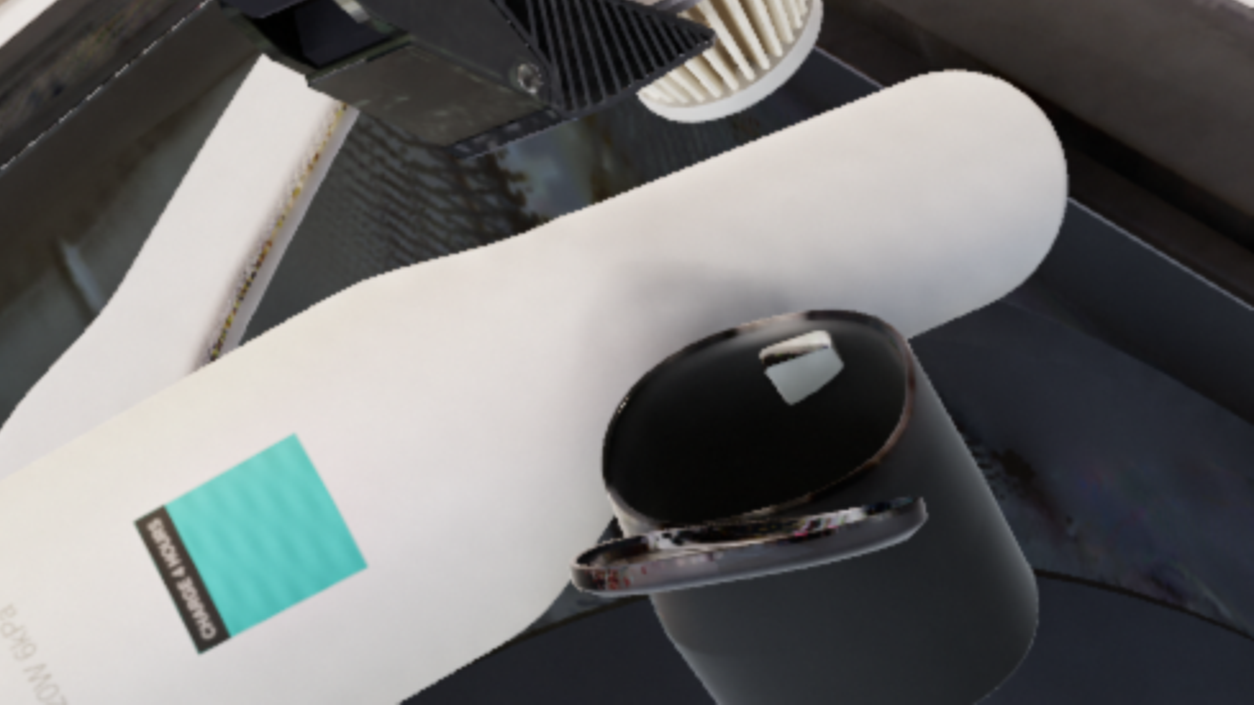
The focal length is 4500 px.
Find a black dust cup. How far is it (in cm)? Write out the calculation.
Pixel: (827, 452)
Edge pixels: (612, 507), (996, 507)
Size in pixels = 996 - 612 = 384 px
Physical size ≈ 7.2 cm
Distance = focal length × physical size / size in pixels = 4500 × 7.2 / 384 = 84.4 cm
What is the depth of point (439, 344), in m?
0.86
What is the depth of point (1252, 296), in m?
0.89
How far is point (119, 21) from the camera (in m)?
1.10
